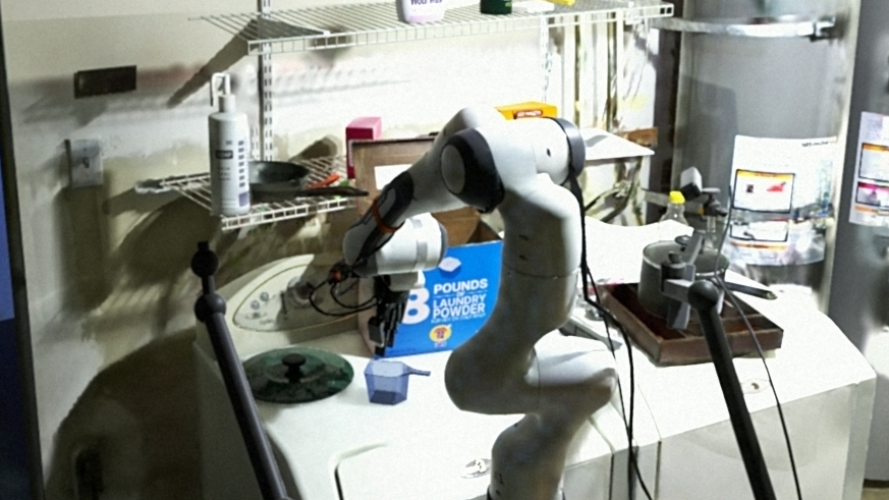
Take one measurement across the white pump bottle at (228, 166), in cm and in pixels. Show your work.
True size ≈ 29.7 cm
Endpoints: (225, 74), (230, 216)
Apparent size = √((230 - 225)² + (216 - 74)²) = 142 px
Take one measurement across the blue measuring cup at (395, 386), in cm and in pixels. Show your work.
True size ≈ 8.6 cm
Endpoints: (394, 405), (398, 361)
Apparent size = √((398 - 394)² + (405 - 361)²) = 44 px
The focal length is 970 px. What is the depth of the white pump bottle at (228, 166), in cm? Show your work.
Distance from the camera = focal length · true size / apparent size = 970 · 29.7 / 142 = 202.9 cm
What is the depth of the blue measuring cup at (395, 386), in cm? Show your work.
Distance from the camera = focal length · true size / apparent size = 970 · 8.6 / 44 = 189.6 cm
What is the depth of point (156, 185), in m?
2.27
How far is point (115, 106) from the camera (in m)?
2.18
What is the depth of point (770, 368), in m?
2.12
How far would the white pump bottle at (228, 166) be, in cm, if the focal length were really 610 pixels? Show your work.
Distance from the camera = focal length · true size / apparent size = 610 · 29.7 / 142 = 127.6 cm
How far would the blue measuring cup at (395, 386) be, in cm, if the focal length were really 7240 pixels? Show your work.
Distance from the camera = focal length · true size / apparent size = 7240 · 8.6 / 44 = 1415.1 cm
